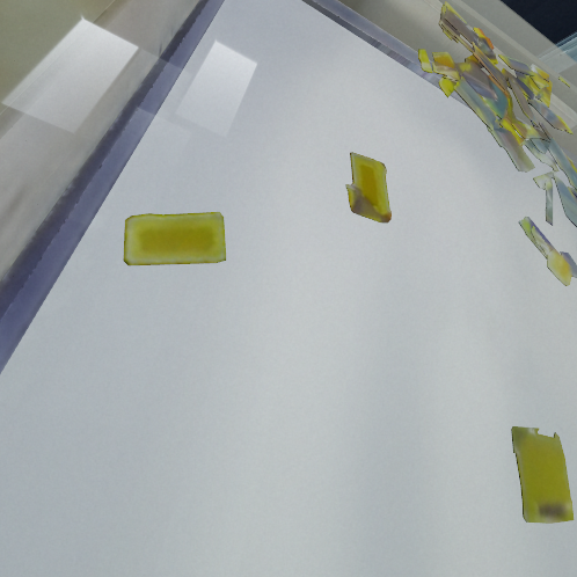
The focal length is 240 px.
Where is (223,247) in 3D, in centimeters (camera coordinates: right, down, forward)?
(-3.2, -2.1, 9.3)

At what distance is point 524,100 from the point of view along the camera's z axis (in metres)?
0.25

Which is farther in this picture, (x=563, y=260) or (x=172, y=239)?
(x=563, y=260)

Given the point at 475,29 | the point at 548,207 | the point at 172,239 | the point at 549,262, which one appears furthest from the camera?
the point at 475,29

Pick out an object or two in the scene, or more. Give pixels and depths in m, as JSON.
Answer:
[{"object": "yellow rectangular slab", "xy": [167, 234], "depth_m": 0.083}]

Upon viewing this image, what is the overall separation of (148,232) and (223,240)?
28mm

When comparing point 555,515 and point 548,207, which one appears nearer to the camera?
point 555,515

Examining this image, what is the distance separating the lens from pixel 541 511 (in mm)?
146

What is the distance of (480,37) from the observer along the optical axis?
0.24m

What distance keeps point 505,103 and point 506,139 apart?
51 millimetres

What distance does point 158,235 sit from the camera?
8.1cm

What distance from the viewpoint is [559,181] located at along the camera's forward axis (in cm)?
23.3

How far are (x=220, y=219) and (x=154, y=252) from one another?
30 mm

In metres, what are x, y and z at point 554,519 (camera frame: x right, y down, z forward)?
(0.116, 0.100, 0.149)

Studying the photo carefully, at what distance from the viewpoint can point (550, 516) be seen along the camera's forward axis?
0.486 ft

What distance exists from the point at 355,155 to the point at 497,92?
204 mm

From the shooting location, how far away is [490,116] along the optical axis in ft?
0.69

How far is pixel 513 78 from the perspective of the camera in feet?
0.83
